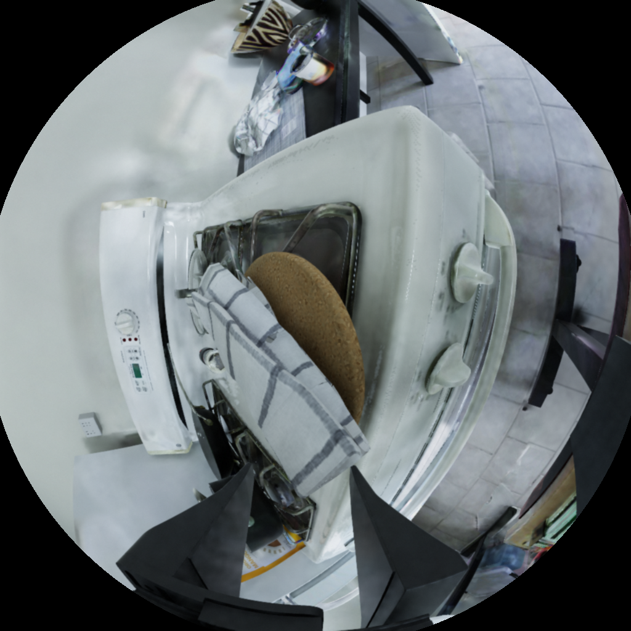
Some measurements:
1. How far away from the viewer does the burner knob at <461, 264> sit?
From the viewpoint of this photo, the burner knob at <461, 264> is 14 centimetres away.
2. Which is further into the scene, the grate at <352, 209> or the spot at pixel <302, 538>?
Between the grate at <352, 209> and the spot at pixel <302, 538>, the one lying at greater depth is the spot at pixel <302, 538>.
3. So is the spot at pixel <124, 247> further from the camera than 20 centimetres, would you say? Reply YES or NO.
YES
